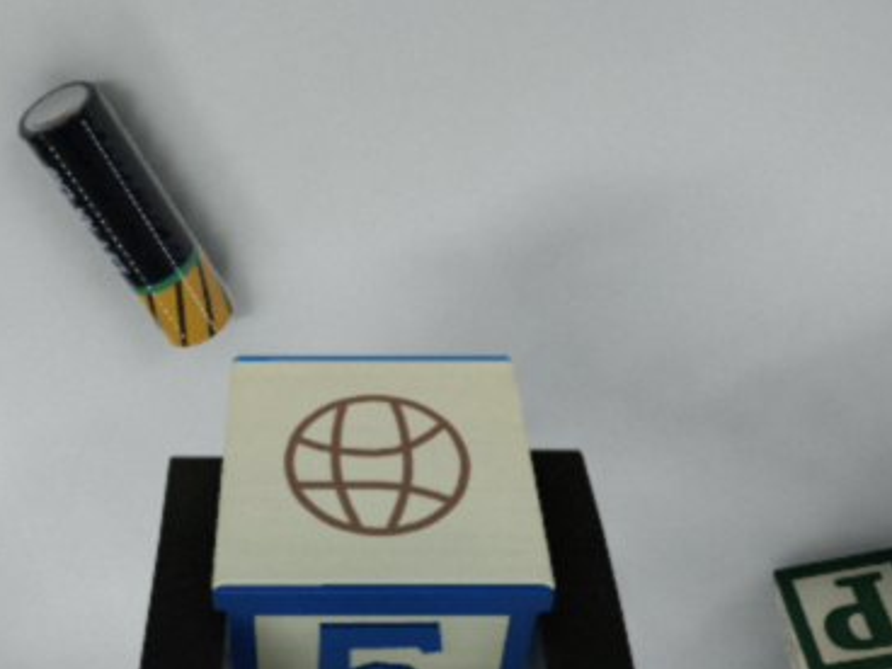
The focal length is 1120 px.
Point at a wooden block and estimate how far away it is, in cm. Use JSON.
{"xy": [338, 638], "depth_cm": 10.0}
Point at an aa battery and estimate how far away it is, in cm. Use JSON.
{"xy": [81, 139], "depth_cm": 17.3}
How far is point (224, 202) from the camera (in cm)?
19.8
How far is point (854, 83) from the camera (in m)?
0.18
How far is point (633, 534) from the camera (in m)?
0.26
